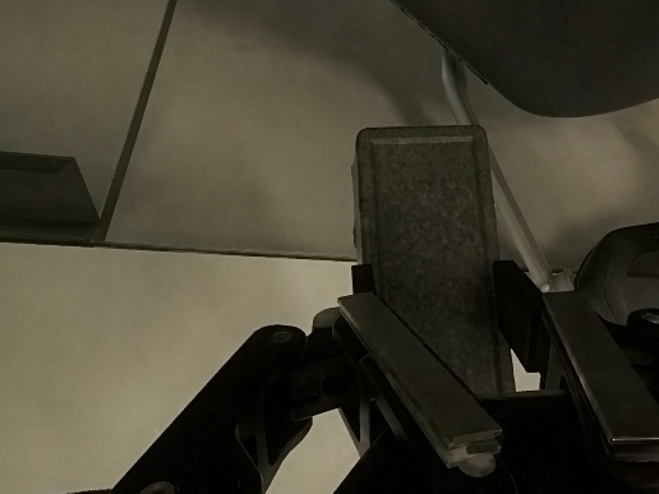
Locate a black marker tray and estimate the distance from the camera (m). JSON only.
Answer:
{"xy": [30, 195], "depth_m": 0.384}

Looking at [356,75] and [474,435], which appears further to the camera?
[356,75]

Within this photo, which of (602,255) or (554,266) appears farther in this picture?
(554,266)

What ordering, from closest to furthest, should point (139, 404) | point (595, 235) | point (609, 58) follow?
1. point (139, 404)
2. point (609, 58)
3. point (595, 235)

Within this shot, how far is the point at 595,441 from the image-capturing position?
3.02 inches

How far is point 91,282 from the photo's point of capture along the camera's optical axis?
0.39 m

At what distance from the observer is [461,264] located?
170 millimetres

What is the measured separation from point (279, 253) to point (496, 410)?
13.65 inches

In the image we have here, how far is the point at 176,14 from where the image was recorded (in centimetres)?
59.6

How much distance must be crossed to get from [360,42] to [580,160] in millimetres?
307

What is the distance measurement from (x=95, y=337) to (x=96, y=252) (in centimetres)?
7.4

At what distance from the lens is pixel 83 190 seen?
0.38 metres

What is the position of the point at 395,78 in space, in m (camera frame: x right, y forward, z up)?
(0.081, 0.594, 0.205)

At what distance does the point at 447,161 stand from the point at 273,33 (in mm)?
497

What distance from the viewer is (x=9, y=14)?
0.55 meters

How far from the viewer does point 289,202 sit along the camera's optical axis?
463mm

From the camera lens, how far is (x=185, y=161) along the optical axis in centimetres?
47.2

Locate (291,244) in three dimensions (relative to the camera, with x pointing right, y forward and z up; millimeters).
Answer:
(-31, 437, 3)
